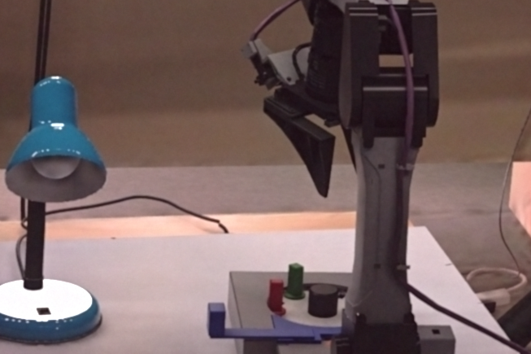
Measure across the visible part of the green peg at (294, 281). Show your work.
Real size ≈ 4.2 cm
Edges: (294, 262), (294, 300)
Size in the image = 300 - 262 = 38 px
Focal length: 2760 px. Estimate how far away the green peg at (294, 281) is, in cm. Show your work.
Distance from the camera = focal length * real size / size in the image = 2760 * 4.2 / 38 = 305.1 cm
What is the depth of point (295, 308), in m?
3.127
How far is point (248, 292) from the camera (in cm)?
313.6
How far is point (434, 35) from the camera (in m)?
2.778
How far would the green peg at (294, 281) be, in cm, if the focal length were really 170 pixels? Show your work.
Distance from the camera = focal length * real size / size in the image = 170 * 4.2 / 38 = 18.8 cm
